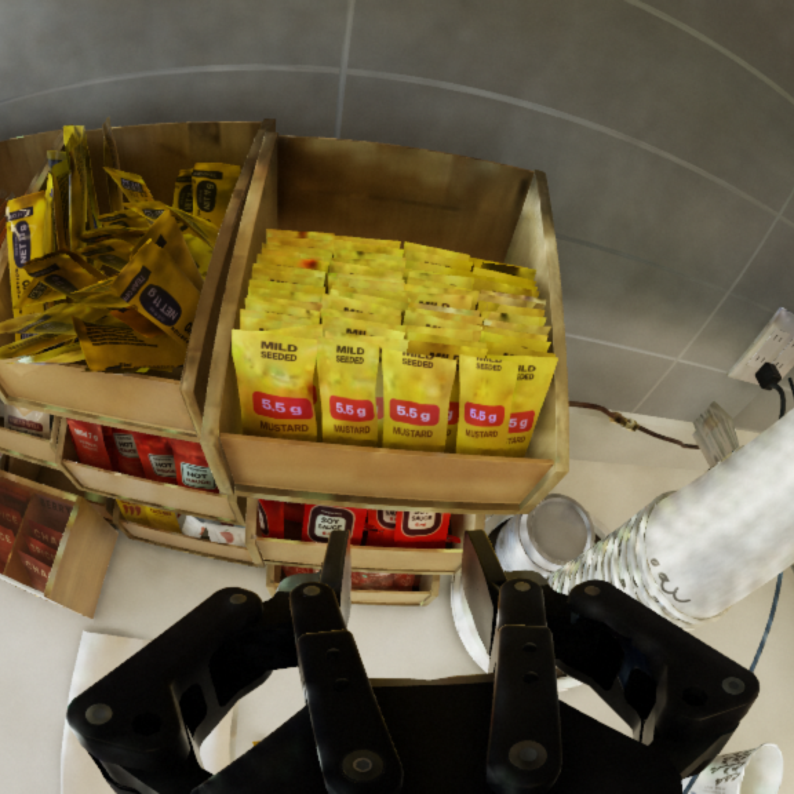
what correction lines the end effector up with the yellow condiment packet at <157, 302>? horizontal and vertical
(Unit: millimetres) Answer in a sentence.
Jog 108 millimetres to the left and 92 millimetres up.

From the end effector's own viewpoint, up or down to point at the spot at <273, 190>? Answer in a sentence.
The answer is up.

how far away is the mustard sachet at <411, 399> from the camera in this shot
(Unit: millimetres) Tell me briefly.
192 millimetres.

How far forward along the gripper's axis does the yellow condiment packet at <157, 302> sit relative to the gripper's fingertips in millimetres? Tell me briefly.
Approx. 38 millimetres.

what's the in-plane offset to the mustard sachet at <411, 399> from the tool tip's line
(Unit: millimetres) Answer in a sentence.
That's 4 millimetres to the right and 47 millimetres up.

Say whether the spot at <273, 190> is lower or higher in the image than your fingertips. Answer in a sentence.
In the image, the spot at <273, 190> appears higher than the fingertips.

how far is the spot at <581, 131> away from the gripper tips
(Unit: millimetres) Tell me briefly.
Looks like 303 millimetres.

